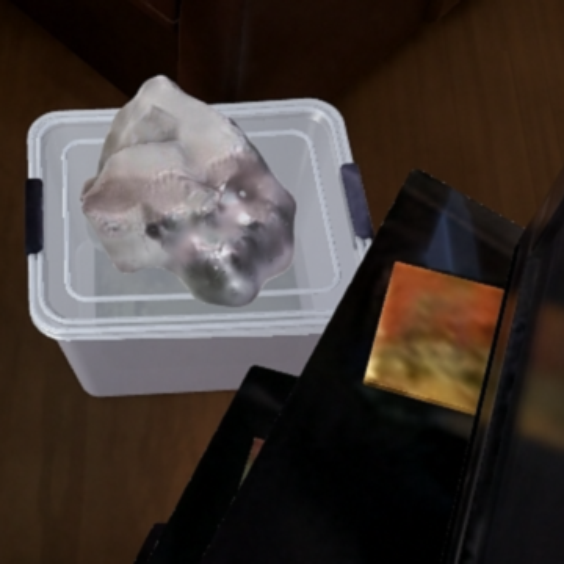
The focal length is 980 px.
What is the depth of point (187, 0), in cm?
129.4
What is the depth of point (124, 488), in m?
1.398
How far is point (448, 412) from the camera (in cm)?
84.6
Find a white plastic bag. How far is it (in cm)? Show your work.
Position in the image: (185, 168)
Edge pixels: (101, 147), (289, 267)
Span in pixels = √((289 − 101)² + (267 − 147)²) = 223 px
Physical span ≈ 28.4 cm
Depth = focal length × physical span / span in pixels = 980 × 28.4 / 223 = 124.8 cm
